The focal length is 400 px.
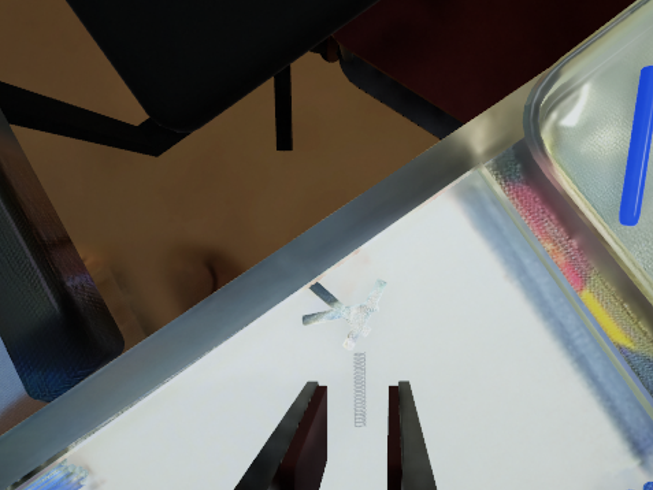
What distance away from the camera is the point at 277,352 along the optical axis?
15.3cm

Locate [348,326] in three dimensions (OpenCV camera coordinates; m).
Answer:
(0.010, 0.029, 0.148)

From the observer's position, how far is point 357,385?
0.149 meters

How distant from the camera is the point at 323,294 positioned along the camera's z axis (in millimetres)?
143

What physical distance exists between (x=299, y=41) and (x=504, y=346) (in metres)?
0.427

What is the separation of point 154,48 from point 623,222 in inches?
19.16

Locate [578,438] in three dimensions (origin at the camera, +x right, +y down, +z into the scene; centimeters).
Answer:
(9.4, 7.1, 13.7)

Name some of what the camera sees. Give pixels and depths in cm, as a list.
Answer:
- solid blue rod [633,189]: 12.0 cm

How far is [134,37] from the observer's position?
46.0 centimetres

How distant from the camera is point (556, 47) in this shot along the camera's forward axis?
0.505m

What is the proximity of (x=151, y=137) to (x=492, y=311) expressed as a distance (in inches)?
20.28

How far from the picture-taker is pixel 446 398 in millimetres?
144

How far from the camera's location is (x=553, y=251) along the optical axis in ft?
0.440

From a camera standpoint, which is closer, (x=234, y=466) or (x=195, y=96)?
(x=234, y=466)

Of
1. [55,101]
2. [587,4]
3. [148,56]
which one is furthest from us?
[587,4]

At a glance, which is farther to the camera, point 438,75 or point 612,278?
point 438,75

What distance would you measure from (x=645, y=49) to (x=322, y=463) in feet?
0.570

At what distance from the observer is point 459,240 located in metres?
0.138
